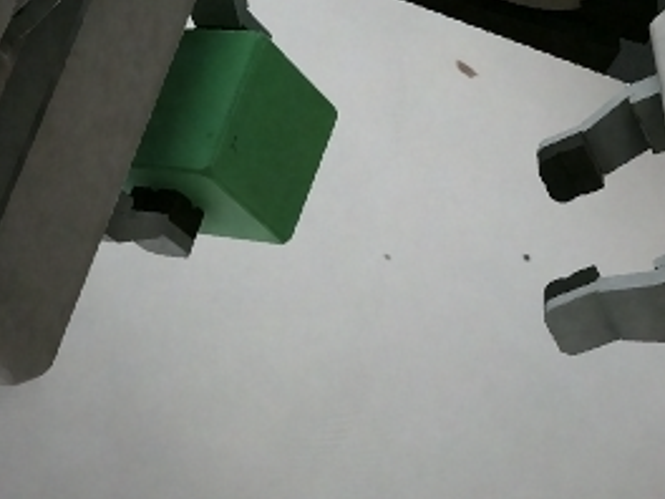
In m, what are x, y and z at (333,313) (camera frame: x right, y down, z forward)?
(0.001, 0.025, 0.691)

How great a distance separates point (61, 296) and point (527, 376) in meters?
0.28

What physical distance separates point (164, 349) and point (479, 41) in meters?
0.24

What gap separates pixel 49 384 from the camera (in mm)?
628

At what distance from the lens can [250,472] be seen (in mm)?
635

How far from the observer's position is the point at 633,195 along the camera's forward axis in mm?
789

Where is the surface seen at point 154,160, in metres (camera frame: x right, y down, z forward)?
(-0.051, -0.026, 0.514)

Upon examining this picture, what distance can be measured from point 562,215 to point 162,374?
0.685ft

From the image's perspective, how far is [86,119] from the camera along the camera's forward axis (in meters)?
0.47

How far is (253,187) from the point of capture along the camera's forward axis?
51.9 centimetres

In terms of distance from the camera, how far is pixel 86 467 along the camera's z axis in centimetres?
61.3

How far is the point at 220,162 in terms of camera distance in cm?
50.6

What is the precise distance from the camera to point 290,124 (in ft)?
1.74

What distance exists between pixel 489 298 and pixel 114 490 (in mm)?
188

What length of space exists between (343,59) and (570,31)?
0.730ft

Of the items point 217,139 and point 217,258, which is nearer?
point 217,139

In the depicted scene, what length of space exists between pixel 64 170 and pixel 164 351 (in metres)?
0.19

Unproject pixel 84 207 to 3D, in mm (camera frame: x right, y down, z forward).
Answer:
(-66, -11, 477)

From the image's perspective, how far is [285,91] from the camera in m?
0.53
